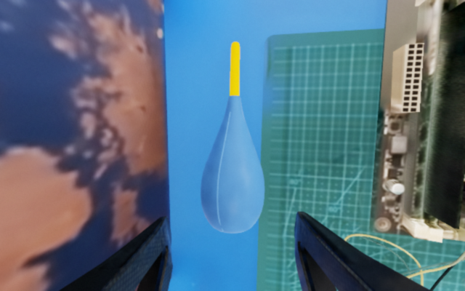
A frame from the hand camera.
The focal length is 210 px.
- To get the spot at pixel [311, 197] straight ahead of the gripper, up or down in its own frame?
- Go down.
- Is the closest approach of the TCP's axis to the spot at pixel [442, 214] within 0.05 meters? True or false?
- false
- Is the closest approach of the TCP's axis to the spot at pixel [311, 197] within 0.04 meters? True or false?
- false
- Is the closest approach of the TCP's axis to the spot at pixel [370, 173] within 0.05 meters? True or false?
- false
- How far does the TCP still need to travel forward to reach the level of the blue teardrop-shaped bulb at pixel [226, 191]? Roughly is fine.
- 0.03 meters forward.
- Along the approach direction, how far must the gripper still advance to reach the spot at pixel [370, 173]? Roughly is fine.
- 0.06 meters.
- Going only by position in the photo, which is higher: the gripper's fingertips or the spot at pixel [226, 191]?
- The spot at pixel [226, 191] is higher in the photo.
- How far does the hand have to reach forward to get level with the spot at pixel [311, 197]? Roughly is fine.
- The spot at pixel [311, 197] is 0.06 meters ahead.
